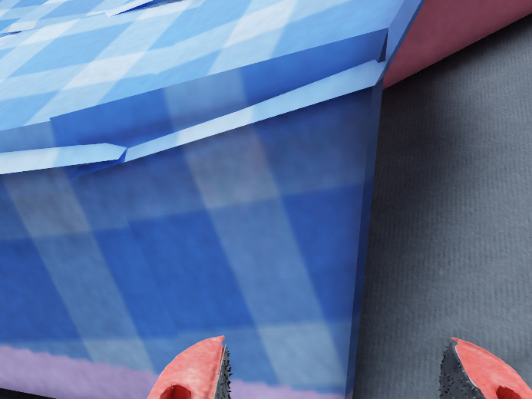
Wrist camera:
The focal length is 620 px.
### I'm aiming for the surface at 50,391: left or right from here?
Left

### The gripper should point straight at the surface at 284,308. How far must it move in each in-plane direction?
Left by 0.8 centimetres, up by 0.1 centimetres

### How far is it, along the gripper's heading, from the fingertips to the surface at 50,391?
3.4 centimetres

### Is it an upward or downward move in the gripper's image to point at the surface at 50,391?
Down

